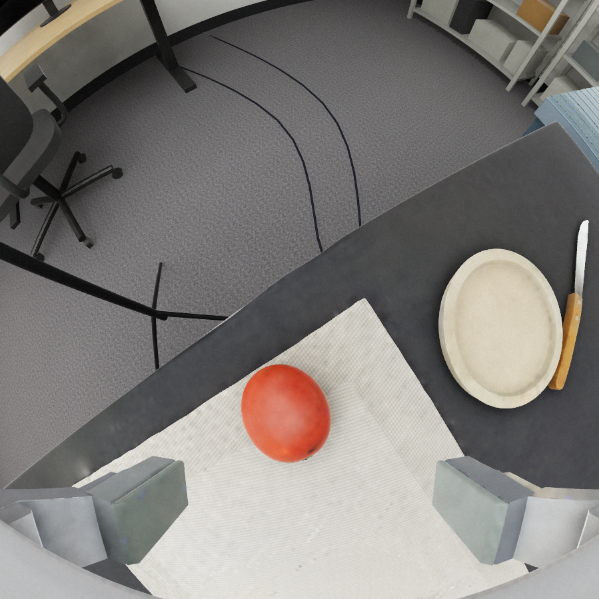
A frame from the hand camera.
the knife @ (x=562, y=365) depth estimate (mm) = 185
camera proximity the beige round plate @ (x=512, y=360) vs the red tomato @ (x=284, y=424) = red tomato
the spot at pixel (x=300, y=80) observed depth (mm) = 1310
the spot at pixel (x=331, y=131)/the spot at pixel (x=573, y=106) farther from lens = spot at pixel (x=331, y=131)
